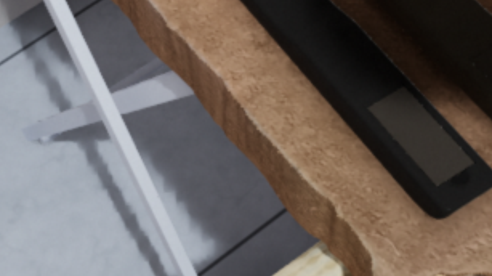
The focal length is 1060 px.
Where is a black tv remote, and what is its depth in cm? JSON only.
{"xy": [306, 24], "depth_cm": 69.5}
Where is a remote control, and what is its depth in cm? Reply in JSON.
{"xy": [438, 15], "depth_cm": 69.2}
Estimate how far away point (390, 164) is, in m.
0.646
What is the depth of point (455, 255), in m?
0.624
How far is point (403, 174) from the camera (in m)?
0.637
